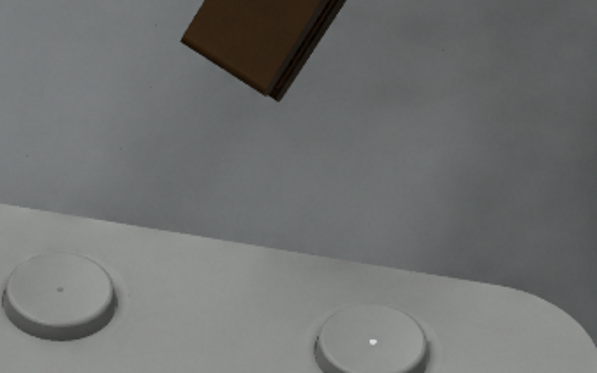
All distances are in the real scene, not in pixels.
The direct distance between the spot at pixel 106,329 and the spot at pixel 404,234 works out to 7.6 cm.
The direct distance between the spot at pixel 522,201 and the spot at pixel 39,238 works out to 8.9 cm.
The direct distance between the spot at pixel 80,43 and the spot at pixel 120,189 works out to 3.4 cm.
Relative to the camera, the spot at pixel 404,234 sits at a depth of 65.3 cm.
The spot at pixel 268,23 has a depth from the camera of 58.6 cm.
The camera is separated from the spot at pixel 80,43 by 68.1 cm.
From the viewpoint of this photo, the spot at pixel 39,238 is 60.1 cm away.
